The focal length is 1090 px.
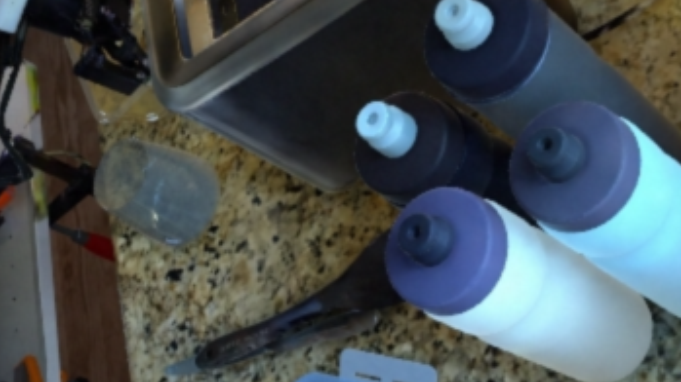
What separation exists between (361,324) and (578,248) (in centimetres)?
30.7

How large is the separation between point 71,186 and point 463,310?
0.880 metres

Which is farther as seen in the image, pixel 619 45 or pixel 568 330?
pixel 619 45

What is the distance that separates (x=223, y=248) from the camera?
3.168ft

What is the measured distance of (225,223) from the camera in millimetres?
974

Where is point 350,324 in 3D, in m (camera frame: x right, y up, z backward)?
(0.008, -0.103, -0.842)

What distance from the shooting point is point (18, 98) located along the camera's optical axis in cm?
139.0

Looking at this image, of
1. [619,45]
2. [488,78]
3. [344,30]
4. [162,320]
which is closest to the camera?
[488,78]

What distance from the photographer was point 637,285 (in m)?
0.609

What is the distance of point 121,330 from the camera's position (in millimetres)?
2380

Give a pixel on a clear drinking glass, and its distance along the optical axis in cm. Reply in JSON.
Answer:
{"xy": [172, 211], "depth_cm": 93.9}

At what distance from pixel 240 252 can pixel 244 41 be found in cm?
27.0

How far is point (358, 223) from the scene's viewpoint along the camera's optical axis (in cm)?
88.2

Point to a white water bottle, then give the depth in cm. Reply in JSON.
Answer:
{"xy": [594, 193], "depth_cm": 51.7}

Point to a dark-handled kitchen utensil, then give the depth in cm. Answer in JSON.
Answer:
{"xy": [352, 293], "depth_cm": 84.7}

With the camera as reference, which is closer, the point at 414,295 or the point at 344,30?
the point at 414,295

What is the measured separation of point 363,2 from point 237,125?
0.145 metres

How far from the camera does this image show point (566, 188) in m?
0.525

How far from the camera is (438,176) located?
60.6 cm

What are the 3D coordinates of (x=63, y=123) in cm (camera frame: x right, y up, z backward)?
(-68.5, 16.6, -274.6)
